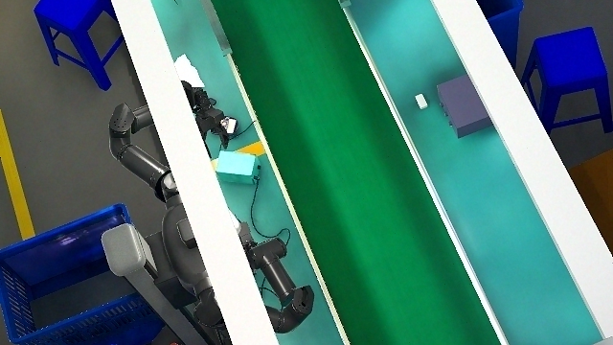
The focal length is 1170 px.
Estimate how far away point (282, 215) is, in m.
4.57
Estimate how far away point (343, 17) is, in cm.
490.8
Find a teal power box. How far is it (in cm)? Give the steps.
Position in the image: (231, 168)
Edges: (216, 165), (259, 170)
Size in pixels = √((259 - 216)² + (170 - 165)²) = 43 px
Real size ≈ 17.2 cm
Depth = focal length · real size / size in pixels = 1170 · 17.2 / 43 = 468.0 cm
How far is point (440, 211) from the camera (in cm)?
447.1
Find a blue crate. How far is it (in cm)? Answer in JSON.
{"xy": [50, 264], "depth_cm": 506.4}
